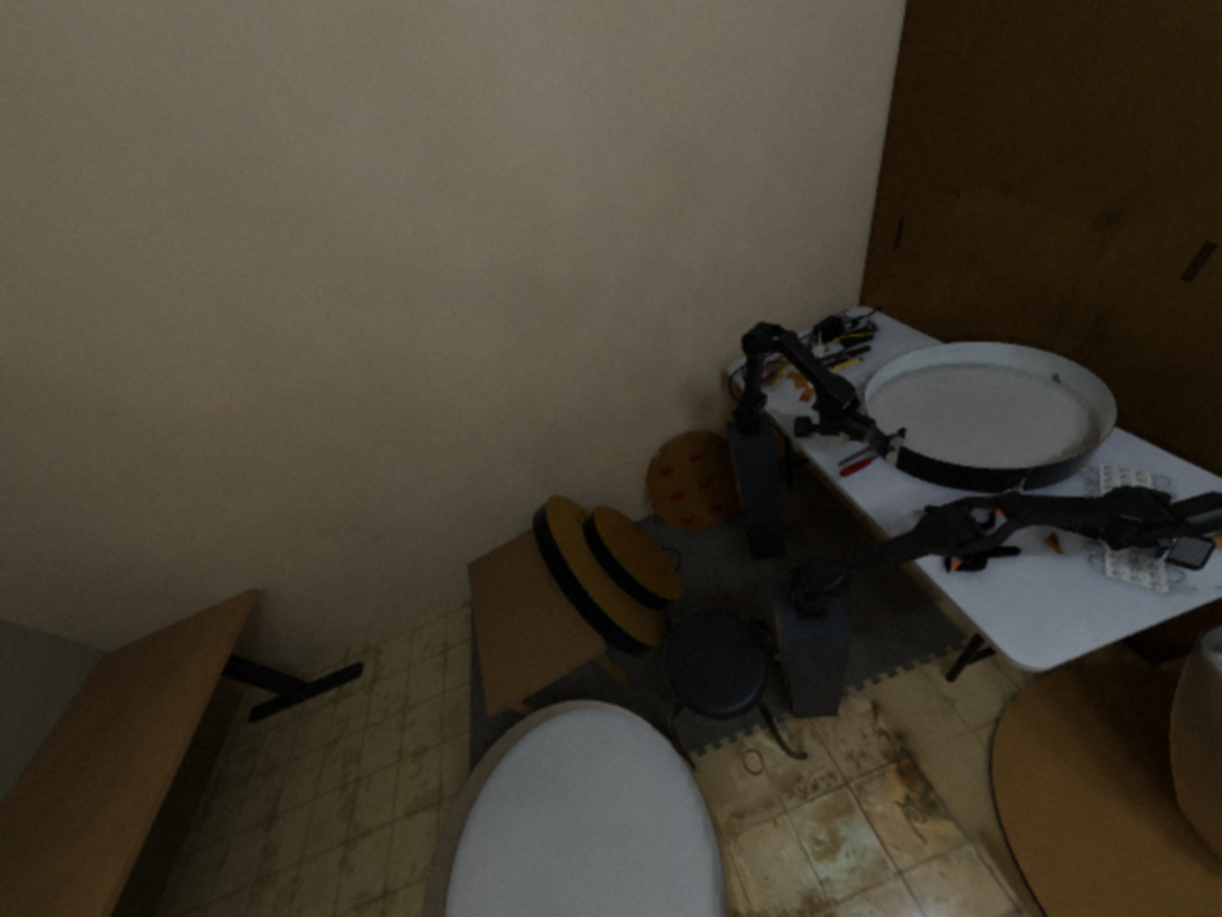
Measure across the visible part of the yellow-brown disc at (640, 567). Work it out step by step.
Real span ≈ 49.7 cm
Endpoints: (588, 514), (675, 602)
Span in pixels = √((675 − 588)² + (602 − 514)²) = 124 px
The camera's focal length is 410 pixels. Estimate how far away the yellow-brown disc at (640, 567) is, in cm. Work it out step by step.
Distance from the camera = focal length × real span ÷ span in pixels = 410 × 49.7 ÷ 124 = 164.3 cm
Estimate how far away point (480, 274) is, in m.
1.28
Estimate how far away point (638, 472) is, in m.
2.00
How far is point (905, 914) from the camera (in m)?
1.07
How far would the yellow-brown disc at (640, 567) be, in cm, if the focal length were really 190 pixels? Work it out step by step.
Distance from the camera = focal length × real span ÷ span in pixels = 190 × 49.7 ÷ 124 = 76.2 cm
